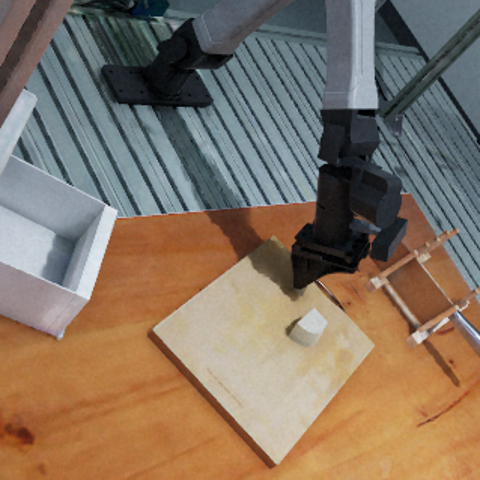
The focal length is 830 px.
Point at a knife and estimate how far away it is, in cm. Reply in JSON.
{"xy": [420, 298], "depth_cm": 142.5}
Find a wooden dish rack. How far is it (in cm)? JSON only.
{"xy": [459, 303], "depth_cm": 141.5}
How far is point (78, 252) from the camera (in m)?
1.041
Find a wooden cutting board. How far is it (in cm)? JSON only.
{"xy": [240, 363], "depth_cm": 113.6}
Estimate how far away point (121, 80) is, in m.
1.319
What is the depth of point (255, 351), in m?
1.166
